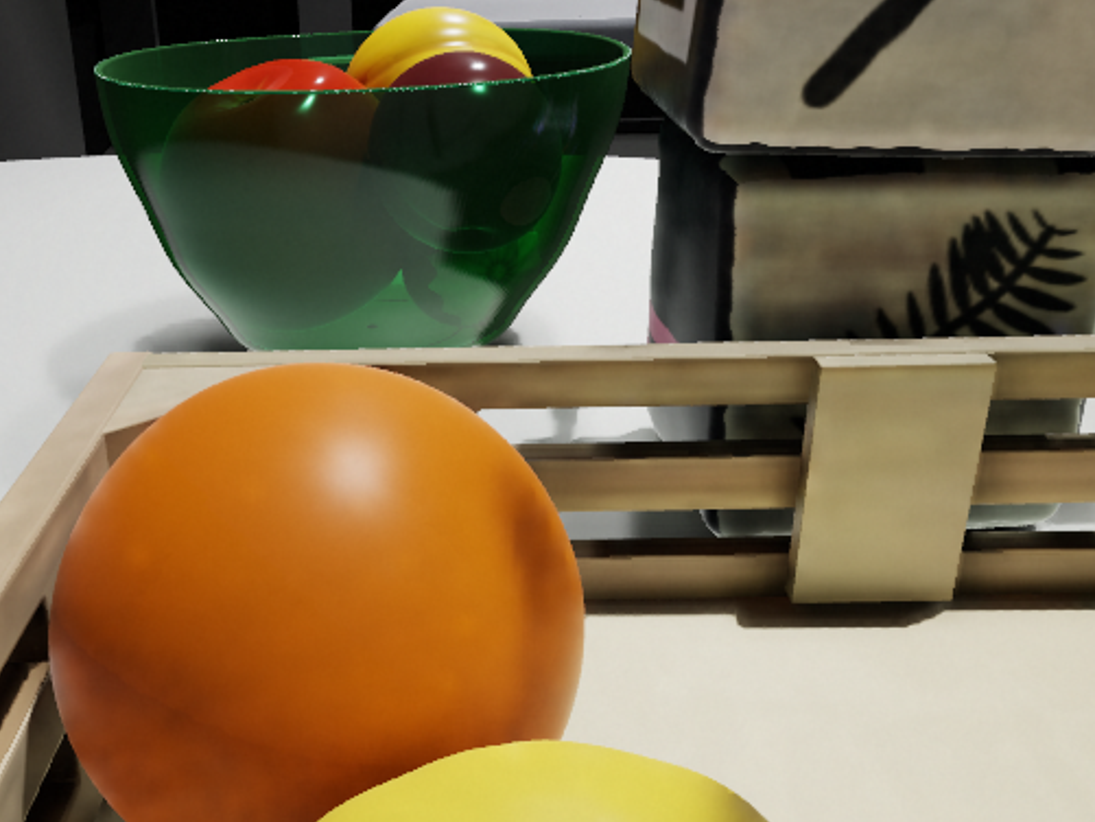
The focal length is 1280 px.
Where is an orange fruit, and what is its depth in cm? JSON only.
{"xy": [265, 683], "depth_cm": 13.6}
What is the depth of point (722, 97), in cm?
22.6
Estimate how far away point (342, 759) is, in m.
0.138
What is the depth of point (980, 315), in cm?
24.9
